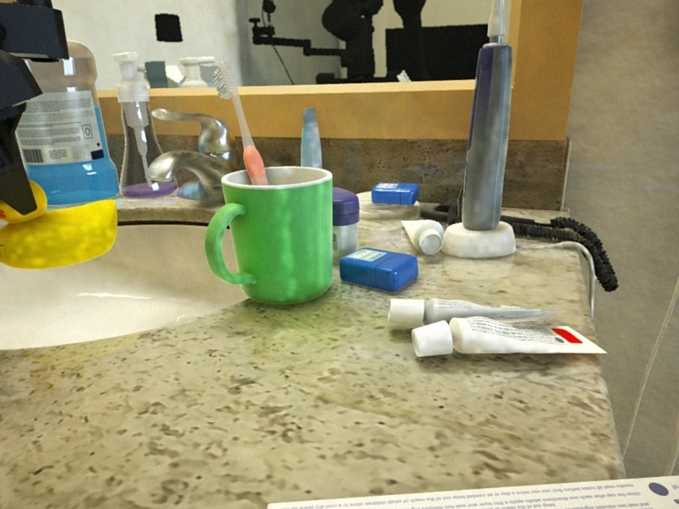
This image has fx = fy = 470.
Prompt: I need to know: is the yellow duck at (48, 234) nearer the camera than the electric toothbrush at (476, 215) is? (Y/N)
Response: Y

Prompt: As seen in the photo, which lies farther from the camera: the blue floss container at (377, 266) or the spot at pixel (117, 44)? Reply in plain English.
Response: The spot at pixel (117, 44), it's more distant.

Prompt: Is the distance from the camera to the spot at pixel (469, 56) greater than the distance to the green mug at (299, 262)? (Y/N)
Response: Y

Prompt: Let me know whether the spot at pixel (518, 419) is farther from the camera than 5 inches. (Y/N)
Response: Y

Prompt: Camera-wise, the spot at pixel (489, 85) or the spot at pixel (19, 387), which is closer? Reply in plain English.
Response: The spot at pixel (19, 387) is in front.

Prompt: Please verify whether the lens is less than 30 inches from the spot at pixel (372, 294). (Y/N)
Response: Y

